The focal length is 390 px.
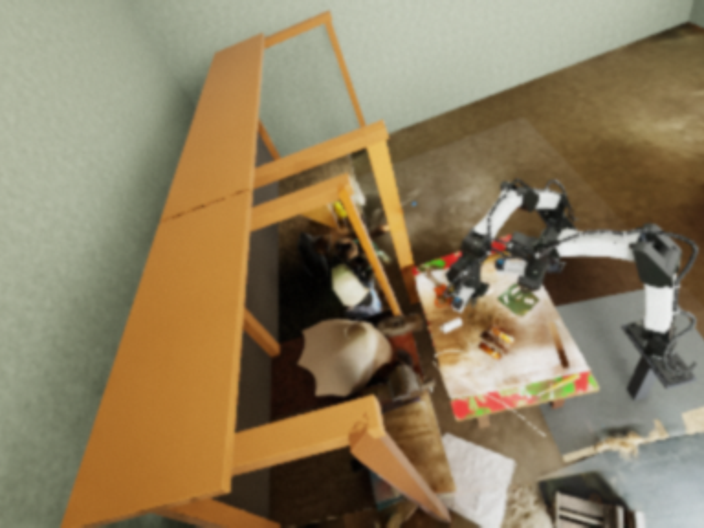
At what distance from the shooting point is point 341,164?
2646 mm

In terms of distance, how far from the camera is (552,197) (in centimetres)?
142.0

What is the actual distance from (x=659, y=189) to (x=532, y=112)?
0.994 m

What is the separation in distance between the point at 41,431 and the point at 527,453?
4.881ft

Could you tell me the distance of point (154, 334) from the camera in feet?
3.067

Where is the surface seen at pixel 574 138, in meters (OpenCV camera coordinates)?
(1.311, -0.740, 2.318)

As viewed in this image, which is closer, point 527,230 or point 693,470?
point 693,470

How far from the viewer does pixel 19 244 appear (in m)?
1.148

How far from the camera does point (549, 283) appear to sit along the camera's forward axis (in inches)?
69.79

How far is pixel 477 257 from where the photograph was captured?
1.238m

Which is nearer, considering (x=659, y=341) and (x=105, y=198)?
(x=659, y=341)

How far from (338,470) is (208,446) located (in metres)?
0.754

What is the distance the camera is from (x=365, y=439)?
657 millimetres

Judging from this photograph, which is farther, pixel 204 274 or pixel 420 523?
pixel 420 523

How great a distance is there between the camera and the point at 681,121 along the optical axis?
7.001 feet

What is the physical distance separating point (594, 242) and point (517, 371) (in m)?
0.482

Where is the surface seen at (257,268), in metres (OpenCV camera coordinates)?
(-0.454, 0.022, 1.892)
